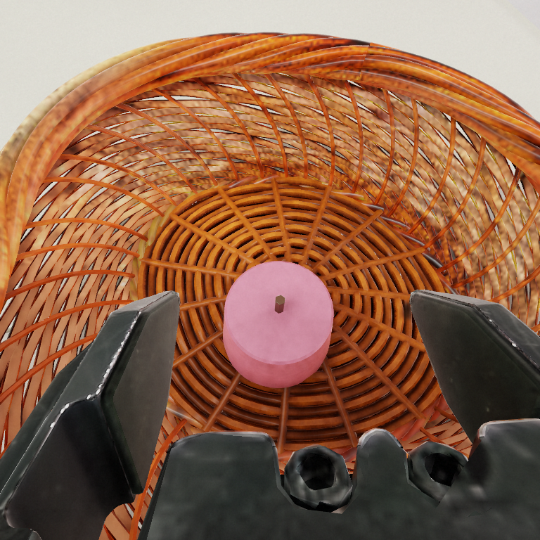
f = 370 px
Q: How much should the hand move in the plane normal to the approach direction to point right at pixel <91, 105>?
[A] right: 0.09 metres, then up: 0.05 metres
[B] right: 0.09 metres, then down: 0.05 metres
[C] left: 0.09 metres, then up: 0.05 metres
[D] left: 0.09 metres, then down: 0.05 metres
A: C
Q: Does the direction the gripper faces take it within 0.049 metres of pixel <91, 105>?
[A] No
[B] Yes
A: A
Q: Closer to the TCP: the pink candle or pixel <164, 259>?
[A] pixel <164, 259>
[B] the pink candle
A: B
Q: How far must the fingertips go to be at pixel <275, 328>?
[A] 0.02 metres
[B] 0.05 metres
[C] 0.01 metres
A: B
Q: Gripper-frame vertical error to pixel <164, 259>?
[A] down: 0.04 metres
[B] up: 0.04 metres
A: A
